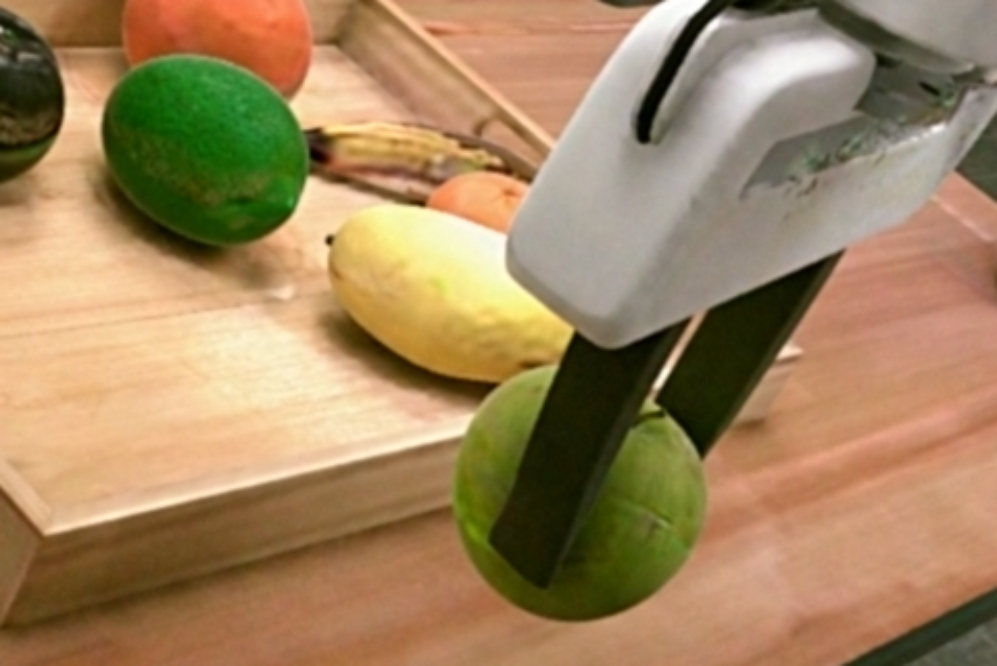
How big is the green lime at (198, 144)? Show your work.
Actual size ≈ 8.2 cm
Edges: (106, 98), (302, 196)
Size in pixels = √((302 - 106)² + (196 - 98)²) = 219 px
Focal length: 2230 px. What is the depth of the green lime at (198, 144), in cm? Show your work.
Distance = focal length · actual size / size in pixels = 2230 · 8.2 / 219 = 83.5 cm
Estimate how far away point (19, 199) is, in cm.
80.4
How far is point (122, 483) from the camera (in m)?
0.690
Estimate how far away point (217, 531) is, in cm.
66.5
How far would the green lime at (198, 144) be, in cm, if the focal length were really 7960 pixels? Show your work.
Distance = focal length · actual size / size in pixels = 7960 · 8.2 / 219 = 298.0 cm
